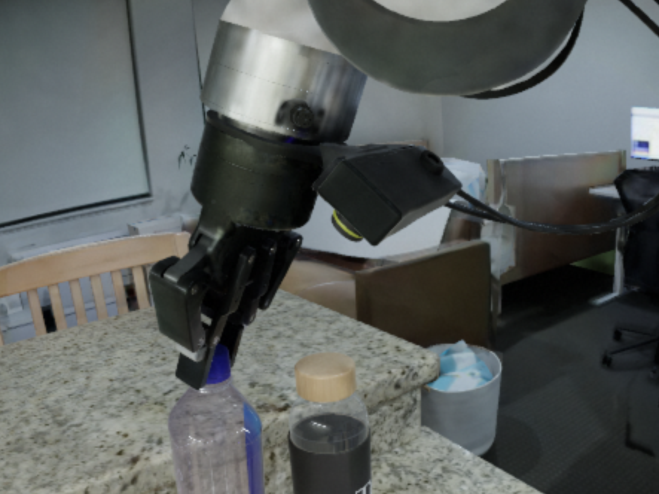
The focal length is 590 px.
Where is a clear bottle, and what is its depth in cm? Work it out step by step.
Location: (217, 414)
Endpoints: (175, 480), (264, 468)
Apparent size = sqrt((264 - 175)^2 + (480 - 468)^2) = 90 px
Actual size: about 6.6 cm
Distance from the camera = focal length * actual size / apparent size = 590 * 6.6 / 90 = 43.3 cm
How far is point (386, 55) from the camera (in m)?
0.173
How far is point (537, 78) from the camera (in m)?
0.221
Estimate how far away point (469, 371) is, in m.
2.133
